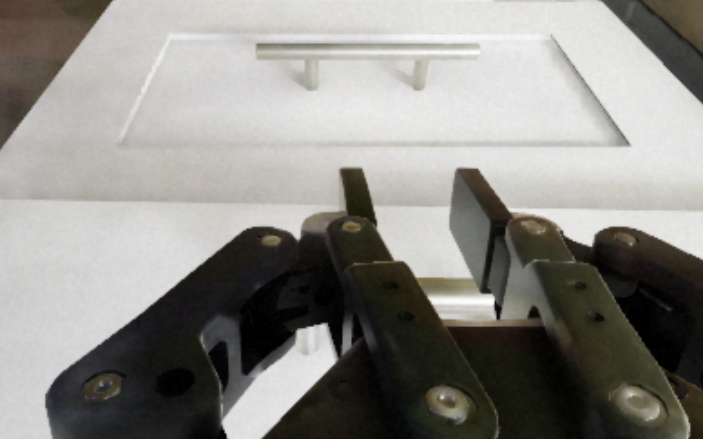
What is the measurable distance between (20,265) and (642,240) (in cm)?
22.2

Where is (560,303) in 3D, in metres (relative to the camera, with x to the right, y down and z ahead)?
(0.035, 0.013, 0.094)

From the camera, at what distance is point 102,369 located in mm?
80

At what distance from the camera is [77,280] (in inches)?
8.48

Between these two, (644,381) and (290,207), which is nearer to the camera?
(644,381)

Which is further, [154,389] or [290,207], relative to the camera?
[290,207]

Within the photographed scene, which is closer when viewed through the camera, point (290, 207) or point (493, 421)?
point (493, 421)

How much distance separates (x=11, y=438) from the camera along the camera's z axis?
0.172m

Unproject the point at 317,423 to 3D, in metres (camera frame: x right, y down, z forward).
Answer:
(-0.005, 0.028, 0.079)

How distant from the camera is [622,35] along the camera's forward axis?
44.1 centimetres

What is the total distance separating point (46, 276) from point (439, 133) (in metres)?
0.234

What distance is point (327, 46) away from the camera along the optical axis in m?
0.351

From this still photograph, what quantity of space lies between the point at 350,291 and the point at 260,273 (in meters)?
0.019

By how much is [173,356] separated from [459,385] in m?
0.042

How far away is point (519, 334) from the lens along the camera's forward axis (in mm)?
99

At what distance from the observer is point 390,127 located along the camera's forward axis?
346 millimetres

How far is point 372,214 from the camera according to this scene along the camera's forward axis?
13.7 centimetres

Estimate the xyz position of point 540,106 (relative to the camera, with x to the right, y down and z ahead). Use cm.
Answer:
(12.9, -8.0, 37.0)

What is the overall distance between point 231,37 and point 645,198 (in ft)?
1.040

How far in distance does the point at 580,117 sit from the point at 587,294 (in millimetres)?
299

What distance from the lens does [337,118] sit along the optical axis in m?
0.351
